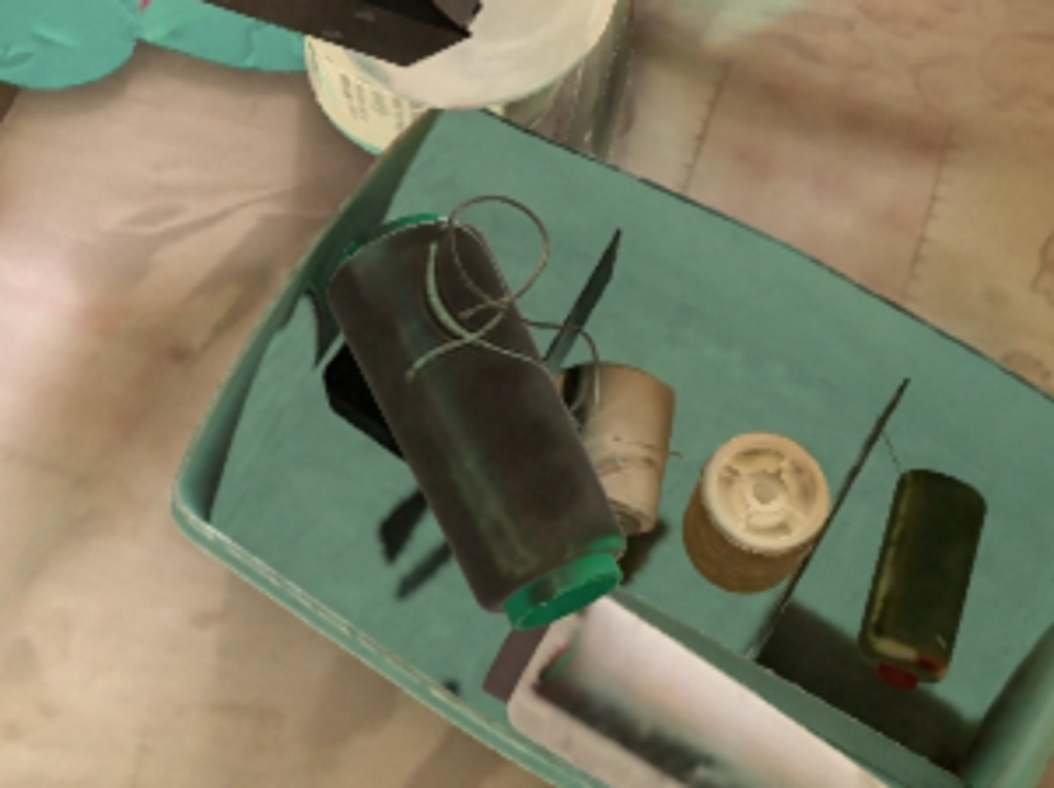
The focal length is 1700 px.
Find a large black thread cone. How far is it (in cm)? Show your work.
Location: (477, 404)
Opposite edges: (382, 224), (575, 612)
Size in pixels = √((575 - 382)² + (612 - 224)²) = 433 px
True size ≈ 11.7 cm
Depth = focal length × true size / size in pixels = 1700 × 11.7 / 433 = 45.9 cm
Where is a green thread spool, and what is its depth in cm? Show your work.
Location: (905, 583)
Opposite edges: (895, 685), (947, 476)
Size in pixels = √((947 - 895)² + (685 - 476)²) = 215 px
True size ≈ 6.0 cm
Depth = focal length × true size / size in pixels = 1700 × 6.0 / 215 = 47.4 cm
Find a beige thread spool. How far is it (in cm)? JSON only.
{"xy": [632, 415], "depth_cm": 48.9}
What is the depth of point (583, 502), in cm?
44.0
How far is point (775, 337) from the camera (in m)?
0.53
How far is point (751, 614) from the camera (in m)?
0.50
